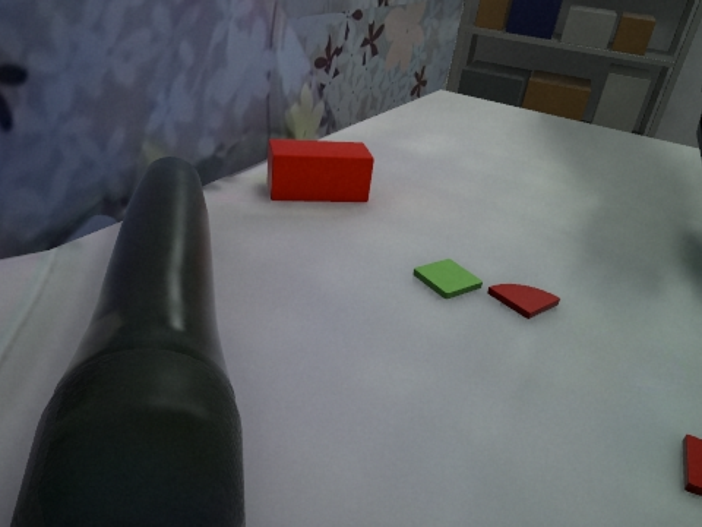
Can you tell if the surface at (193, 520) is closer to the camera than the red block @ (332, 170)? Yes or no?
yes
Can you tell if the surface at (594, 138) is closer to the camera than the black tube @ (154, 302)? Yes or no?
no
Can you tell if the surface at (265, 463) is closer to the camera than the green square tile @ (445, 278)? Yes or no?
yes
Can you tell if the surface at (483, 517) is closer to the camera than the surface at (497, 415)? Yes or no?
yes
